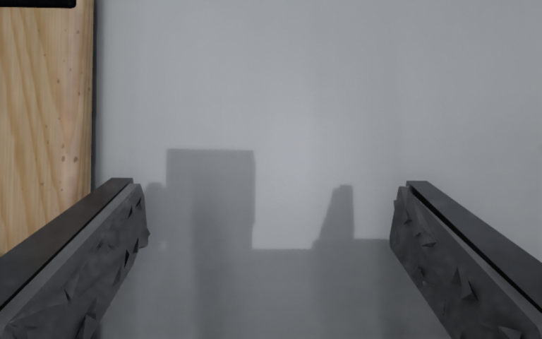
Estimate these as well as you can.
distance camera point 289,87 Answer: 111 millimeters.
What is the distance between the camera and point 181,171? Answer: 110 millimeters.
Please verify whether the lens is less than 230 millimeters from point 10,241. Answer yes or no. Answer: Yes.
